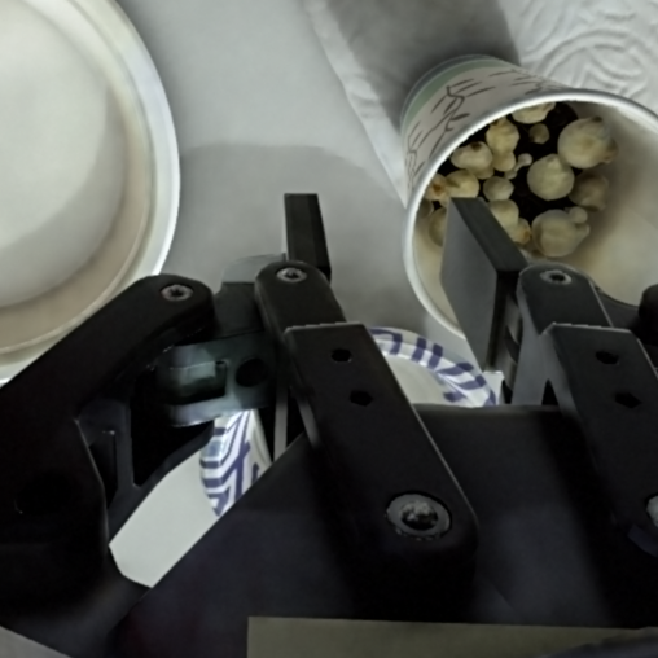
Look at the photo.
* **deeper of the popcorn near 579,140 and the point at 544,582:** the popcorn near 579,140
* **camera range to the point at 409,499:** 8 cm
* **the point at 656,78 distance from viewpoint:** 33 cm
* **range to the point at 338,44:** 31 cm
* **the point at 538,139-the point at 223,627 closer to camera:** the point at 223,627
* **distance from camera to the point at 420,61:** 32 cm
